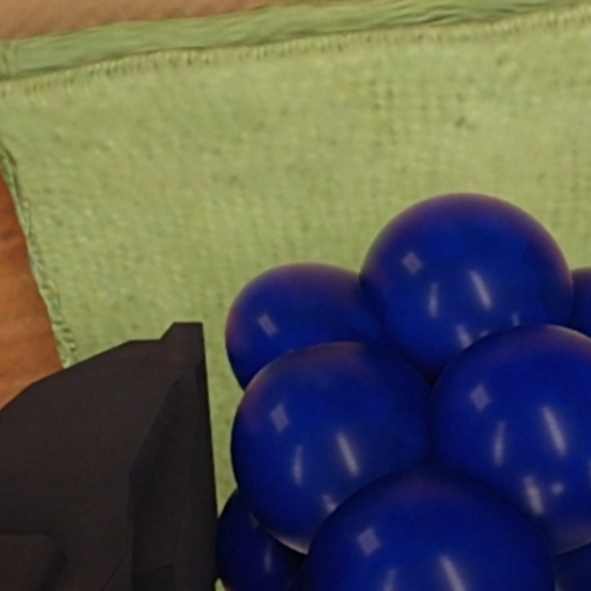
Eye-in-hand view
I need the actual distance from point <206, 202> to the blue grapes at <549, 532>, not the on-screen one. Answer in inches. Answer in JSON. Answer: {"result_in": 3.4}
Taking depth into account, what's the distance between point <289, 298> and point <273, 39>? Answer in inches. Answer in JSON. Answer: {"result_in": 2.6}
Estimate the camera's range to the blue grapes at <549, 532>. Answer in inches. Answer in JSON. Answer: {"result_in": 3.4}
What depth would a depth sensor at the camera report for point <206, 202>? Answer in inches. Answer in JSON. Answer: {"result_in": 6.3}
